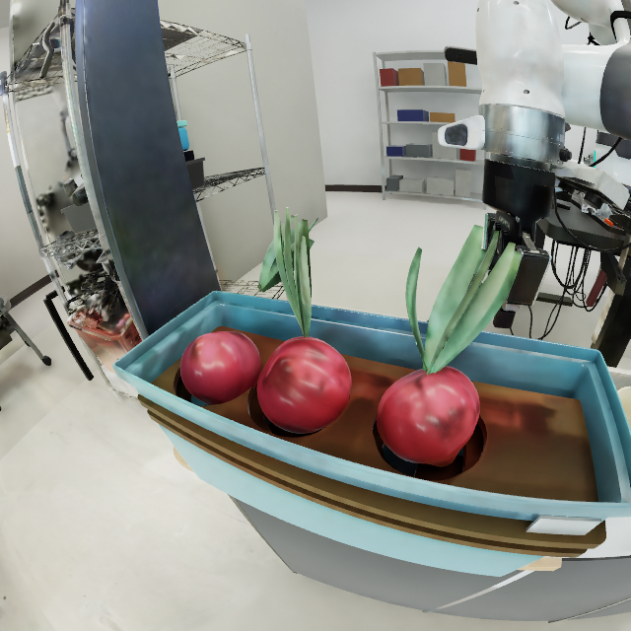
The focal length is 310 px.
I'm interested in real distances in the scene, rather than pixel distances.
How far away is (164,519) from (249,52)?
175.4 centimetres

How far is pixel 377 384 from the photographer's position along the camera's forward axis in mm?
157

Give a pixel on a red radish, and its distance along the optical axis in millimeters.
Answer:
[298,390], 143 millimeters

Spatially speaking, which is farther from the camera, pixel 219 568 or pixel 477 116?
pixel 219 568

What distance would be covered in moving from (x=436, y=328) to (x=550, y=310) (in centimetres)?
173.4

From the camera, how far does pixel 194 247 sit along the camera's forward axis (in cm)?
21.9

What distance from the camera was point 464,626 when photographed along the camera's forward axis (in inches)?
15.67

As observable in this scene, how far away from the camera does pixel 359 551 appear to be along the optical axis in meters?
0.263

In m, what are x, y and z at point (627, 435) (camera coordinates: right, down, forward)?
(0.130, 0.050, 0.077)

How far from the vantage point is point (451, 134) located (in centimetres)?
25.9

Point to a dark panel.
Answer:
[168,264]

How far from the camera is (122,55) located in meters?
0.118

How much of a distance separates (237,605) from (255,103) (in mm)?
1731

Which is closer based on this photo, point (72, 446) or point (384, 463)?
point (384, 463)

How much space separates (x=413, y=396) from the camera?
12.2 cm

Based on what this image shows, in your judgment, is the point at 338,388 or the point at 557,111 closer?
the point at 338,388

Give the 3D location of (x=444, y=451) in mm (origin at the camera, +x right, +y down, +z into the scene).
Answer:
(54, 57, 115)

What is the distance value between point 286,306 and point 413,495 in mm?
137

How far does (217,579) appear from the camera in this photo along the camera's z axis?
567 mm
